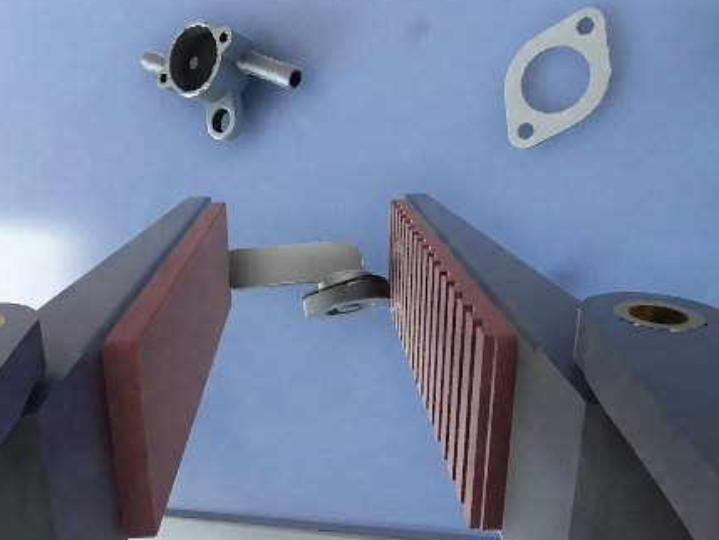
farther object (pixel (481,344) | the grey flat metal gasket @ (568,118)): The grey flat metal gasket @ (568,118)
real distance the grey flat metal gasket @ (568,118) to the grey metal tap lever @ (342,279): 2 inches
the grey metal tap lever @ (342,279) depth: 5 inches
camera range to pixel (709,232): 5 inches
